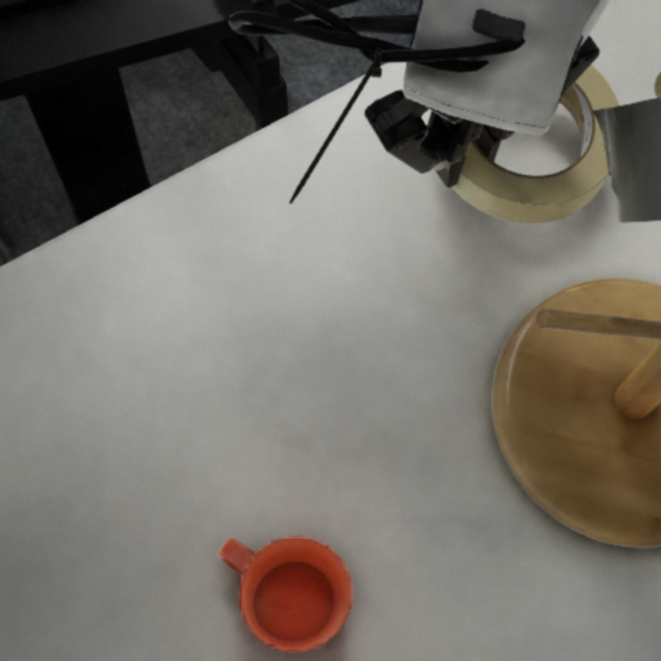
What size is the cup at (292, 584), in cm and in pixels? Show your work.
Real span ≈ 5.7 cm
Endpoints: (239, 606), (345, 563)
Apparent span = sqrt((345 - 239)^2 + (606 - 563)^2) = 114 px
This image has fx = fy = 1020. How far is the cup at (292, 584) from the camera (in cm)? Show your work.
Depth = focal length * real span / apparent span = 1020 * 5.7 / 114 = 51.0 cm
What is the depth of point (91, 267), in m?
0.61
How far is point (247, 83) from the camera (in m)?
0.72
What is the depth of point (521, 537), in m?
0.58
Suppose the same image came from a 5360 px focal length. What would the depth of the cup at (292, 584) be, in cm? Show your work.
Depth = focal length * real span / apparent span = 5360 * 5.7 / 114 = 268.0 cm
